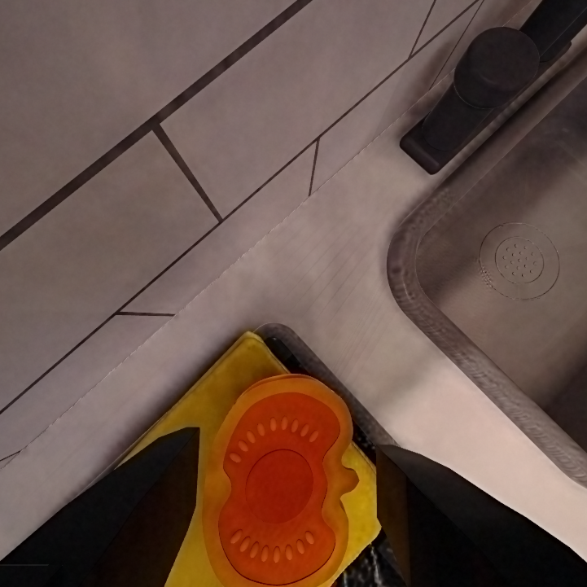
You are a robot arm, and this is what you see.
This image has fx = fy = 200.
need distance point (326, 399) to point (341, 122)
Measure in mm. Answer in JSON.

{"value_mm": 104}

What's the range from the camera to point (371, 501) in mm? Answer in JSON.

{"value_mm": 82}

I'd like to know the distance between point (509, 203) and point (384, 117). Measure in mm. Answer in JSON.

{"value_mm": 151}

Of the two, point (384, 117) and point (326, 399), which is closest to the camera? Answer in JSON.

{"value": "point (326, 399)"}

Tell me how far into the scene point (341, 122) sits, measured from the camera. Measure in mm. Answer in JSON.

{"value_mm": 82}

What depth would a depth sensor at the camera report for point (413, 273) in mm? Answer in JSON.

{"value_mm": 102}

